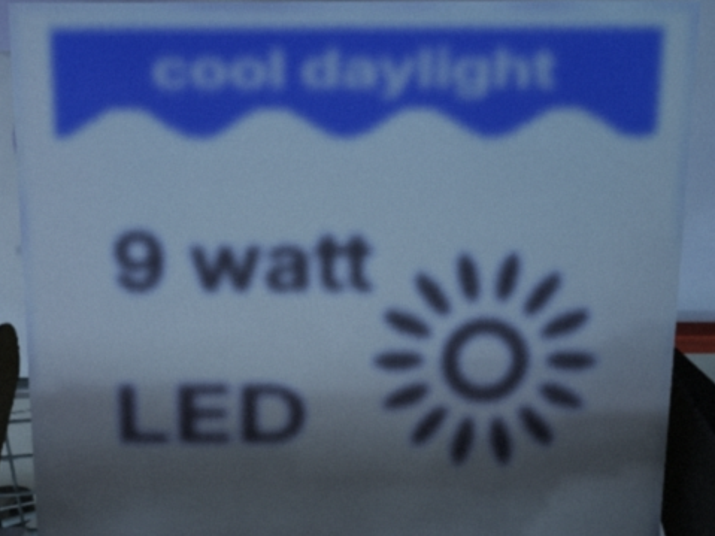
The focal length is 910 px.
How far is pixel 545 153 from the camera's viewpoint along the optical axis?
0.262 feet

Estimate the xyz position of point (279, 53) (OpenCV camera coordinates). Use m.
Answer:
(-0.007, -0.018, 0.077)

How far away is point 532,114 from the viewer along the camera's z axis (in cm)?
7.9

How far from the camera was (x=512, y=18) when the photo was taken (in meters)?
0.078

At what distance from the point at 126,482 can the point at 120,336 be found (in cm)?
1.4

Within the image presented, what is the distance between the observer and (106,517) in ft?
0.270

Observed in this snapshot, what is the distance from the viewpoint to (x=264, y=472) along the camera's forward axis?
0.083 meters

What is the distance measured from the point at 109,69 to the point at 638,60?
0.147ft

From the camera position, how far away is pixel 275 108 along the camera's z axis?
0.254 ft

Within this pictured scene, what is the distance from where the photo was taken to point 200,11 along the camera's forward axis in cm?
7.6

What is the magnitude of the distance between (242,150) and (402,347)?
2.3 centimetres

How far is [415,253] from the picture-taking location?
0.264ft

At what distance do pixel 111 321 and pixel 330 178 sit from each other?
2.3cm

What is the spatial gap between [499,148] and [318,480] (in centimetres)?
3.4

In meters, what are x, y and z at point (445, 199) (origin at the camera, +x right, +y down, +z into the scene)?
(0.008, -0.006, 0.080)

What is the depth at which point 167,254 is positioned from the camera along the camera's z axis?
7.9 cm

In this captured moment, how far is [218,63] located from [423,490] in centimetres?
4.3

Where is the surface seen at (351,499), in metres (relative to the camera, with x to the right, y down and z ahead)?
(-0.001, 0.021, 0.084)
